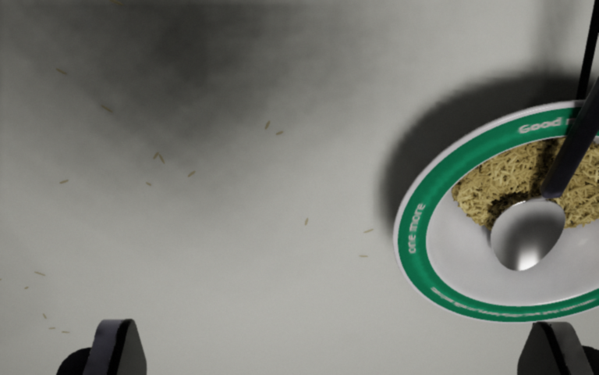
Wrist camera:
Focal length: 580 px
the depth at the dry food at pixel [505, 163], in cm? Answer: 31.5
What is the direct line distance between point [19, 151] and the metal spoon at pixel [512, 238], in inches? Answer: 12.1
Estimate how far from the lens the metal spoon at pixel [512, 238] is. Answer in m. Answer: 0.360
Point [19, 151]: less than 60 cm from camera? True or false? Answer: true
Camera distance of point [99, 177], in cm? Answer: 36.3
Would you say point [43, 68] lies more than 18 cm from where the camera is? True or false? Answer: true
